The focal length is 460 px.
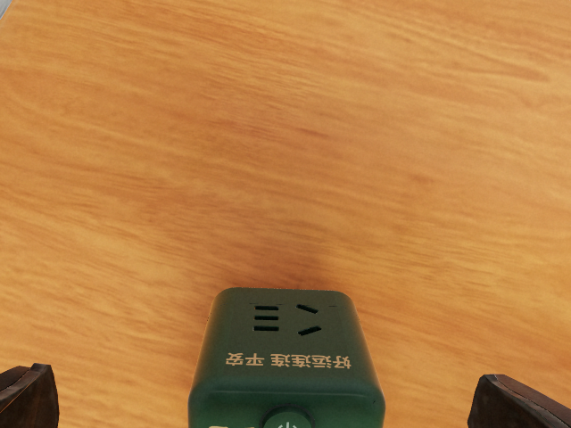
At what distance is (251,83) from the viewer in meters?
0.254

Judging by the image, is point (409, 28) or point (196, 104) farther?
point (409, 28)

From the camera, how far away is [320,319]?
15.7cm

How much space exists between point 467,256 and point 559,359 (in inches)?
2.40

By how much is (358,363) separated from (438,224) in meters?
0.116

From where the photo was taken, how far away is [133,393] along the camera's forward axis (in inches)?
7.71

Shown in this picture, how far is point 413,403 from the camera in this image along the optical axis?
0.657ft

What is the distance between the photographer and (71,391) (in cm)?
19.5

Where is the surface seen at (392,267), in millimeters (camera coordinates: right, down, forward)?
(52, 26, 221)

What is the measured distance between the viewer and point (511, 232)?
0.757 ft

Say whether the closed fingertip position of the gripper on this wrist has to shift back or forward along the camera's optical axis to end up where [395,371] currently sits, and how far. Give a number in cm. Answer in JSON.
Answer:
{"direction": "forward", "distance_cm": 11.3}

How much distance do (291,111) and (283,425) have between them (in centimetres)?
16.8

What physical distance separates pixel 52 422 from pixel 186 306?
118 mm

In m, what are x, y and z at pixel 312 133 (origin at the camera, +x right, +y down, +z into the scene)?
(0.015, -0.043, 0.245)

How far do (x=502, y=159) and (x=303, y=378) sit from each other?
7.04 inches

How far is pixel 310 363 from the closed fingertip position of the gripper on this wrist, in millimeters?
45

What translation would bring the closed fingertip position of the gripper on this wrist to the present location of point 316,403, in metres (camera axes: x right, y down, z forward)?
(0.013, 0.015, 0.035)

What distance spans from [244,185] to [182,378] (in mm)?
95

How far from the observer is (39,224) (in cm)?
22.0

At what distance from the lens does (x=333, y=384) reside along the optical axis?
12.7cm

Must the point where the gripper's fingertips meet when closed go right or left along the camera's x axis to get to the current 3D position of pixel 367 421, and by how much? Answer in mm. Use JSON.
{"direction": "right", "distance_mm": 27}

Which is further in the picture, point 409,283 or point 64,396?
point 409,283

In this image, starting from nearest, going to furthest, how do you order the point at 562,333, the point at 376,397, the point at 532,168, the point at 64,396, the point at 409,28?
the point at 376,397
the point at 64,396
the point at 562,333
the point at 532,168
the point at 409,28

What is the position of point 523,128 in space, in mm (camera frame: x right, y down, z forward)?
(132, -47, 253)

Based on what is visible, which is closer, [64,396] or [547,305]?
[64,396]

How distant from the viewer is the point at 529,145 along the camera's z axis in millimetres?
249

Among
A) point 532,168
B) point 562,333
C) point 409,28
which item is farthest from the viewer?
point 409,28
